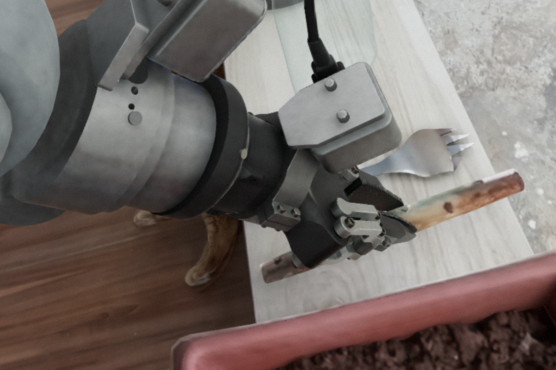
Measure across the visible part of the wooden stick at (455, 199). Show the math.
True size ≈ 1.9 cm
Opposite edges: (452, 189), (461, 215)
Apparent size = √((461 − 452)² + (215 − 189)²) = 28 px
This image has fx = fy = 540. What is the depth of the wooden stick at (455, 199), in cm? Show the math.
Distance from the camera = focal length × true size ÷ apparent size = 540 × 1.9 ÷ 28 = 36.6 cm
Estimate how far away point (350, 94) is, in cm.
25.7
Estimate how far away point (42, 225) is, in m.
1.124
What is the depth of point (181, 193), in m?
0.228
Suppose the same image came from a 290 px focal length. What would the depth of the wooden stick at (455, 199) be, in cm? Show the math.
Distance from the camera = focal length × true size ÷ apparent size = 290 × 1.9 ÷ 28 = 19.7 cm
